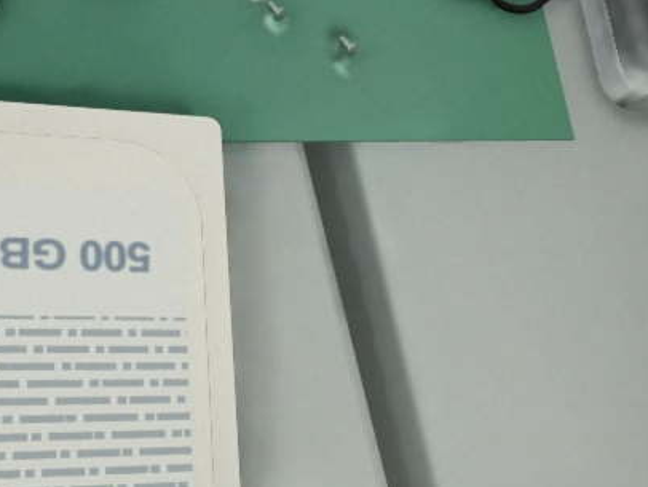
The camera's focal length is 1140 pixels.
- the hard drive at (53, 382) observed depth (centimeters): 29.6
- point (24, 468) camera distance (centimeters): 28.7
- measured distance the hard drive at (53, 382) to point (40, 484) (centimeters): 2.6
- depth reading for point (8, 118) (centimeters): 31.3
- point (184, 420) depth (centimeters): 30.6
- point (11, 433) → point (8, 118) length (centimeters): 8.7
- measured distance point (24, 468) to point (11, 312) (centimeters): 4.0
